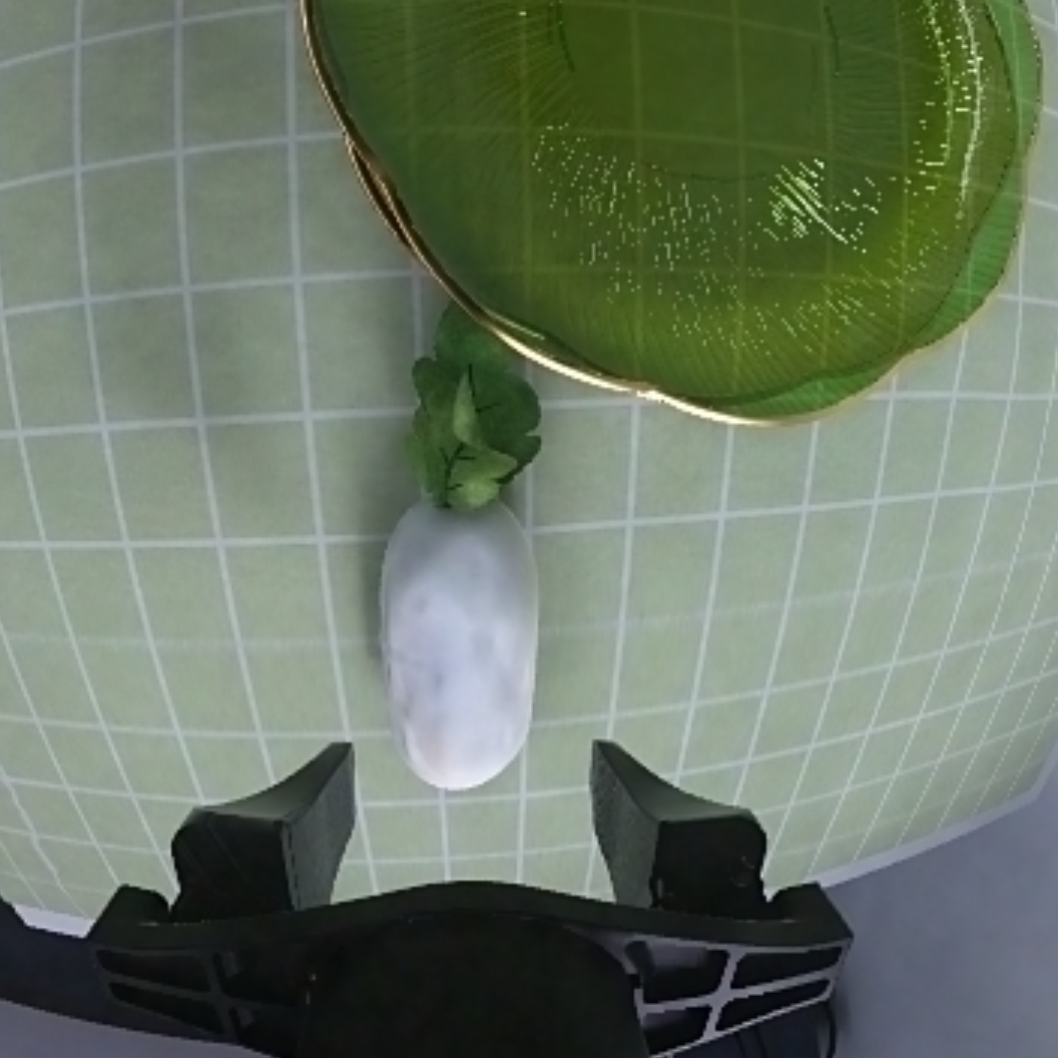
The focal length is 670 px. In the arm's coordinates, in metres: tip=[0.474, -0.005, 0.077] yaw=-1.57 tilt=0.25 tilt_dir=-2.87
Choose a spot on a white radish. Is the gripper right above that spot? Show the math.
White radish: pixel (455, 674)
Going straight down, the gripper lands at: (464, 712)
Offset right in the image ≈ -0.003 m
Offset up in the image ≈ 0.017 m
Image right, in the arm's axes = (cos(yaw), sin(yaw)) = (cos(-1.57), sin(-1.57)) = (0.001, -1.000)
Image up, in the arm's axes = (-sin(yaw), cos(yaw)) = (1.000, 0.001)
Move = offset right × image right + offset up × image up = -0.003 × (0.001, -1.000) + 0.017 × (1.000, 0.001) = (0.017, 0.003) m
New position = tip + move = (0.474, -0.005) + (0.017, 0.003) = (0.491, -0.002) m
Distance to move = √(0.017² + 0.003²) = 0.017 m
Lined up (within 0.02 m)? 0.017 < 0.02, so yes
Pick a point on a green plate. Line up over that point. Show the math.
Green plate: pixel (785, 16)
Going straight down, the gripper lands at: (464, 712)
Offset right in the image ≈ 0.111 m
Offset up in the image ≈ 0.231 m
Image right, in the arm's axes = (cos(yaw), sin(yaw)) = (cos(-1.57), sin(-1.57)) = (0.001, -1.000)
Image up, in the arm's axes = (-sin(yaw), cos(yaw)) = (1.000, 0.001)
Move = offset right × image right + offset up × image up = 0.111 × (0.001, -1.000) + 0.231 × (1.000, 0.001) = (0.231, -0.111) m
New position = tip + move = (0.474, -0.005) + (0.231, -0.111) = (0.705, -0.116) m
Distance to move = √(0.231² + (-0.111)²) = 0.256 m
Already lined up (within 0.02 m)? 0.256 ≥ 0.02, so no
